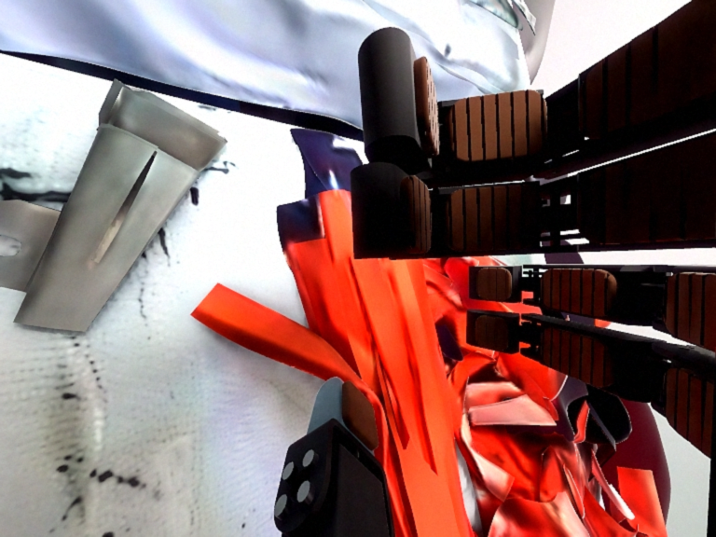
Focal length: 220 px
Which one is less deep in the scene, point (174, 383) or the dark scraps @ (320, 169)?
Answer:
The closer one is point (174, 383).
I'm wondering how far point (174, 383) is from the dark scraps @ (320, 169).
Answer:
It's about 176 mm.
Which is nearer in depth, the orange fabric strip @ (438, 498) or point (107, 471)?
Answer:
Point (107, 471), it seems.
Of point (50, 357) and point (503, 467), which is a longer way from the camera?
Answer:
Point (503, 467) is more distant.
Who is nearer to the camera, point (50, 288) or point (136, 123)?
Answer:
Point (50, 288).
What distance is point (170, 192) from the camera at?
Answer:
It's about 126 mm away.
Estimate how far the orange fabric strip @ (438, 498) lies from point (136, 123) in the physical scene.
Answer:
I'd say 321 mm.
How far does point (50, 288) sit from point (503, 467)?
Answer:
Roughly 363 mm.
